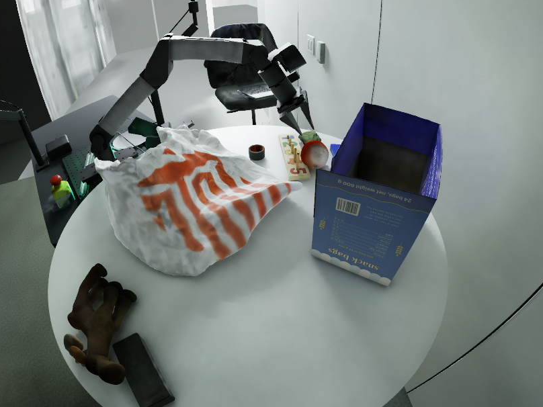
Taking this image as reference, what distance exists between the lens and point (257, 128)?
966mm

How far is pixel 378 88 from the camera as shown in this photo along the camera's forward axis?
1130mm

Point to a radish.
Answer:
[311, 152]

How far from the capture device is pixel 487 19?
51.5 cm

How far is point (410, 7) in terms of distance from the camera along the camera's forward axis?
30.45 inches

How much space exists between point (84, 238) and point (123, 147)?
1.743 ft

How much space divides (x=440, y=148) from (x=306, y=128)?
5.752 feet

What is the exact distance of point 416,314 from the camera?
1.528 ft

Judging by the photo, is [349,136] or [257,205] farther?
[257,205]

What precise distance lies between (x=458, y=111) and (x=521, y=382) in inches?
32.66

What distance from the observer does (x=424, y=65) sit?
0.82 m

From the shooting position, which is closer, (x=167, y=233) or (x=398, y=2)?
(x=167, y=233)

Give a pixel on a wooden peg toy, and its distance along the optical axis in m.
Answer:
(296,171), 0.759 m

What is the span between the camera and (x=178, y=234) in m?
0.53

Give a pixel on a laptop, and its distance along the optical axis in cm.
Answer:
[259,93], 187.9 cm

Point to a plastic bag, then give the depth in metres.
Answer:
(187, 205), 0.560 metres

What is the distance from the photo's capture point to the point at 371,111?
0.58 m

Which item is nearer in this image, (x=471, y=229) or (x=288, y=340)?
(x=288, y=340)

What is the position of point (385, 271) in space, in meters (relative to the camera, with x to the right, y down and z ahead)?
(0.200, 0.120, 0.490)

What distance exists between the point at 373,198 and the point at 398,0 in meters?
0.88

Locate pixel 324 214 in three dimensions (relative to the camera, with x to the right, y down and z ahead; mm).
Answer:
(84, 18, 470)

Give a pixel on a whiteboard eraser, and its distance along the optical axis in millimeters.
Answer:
(153, 392), 347 millimeters
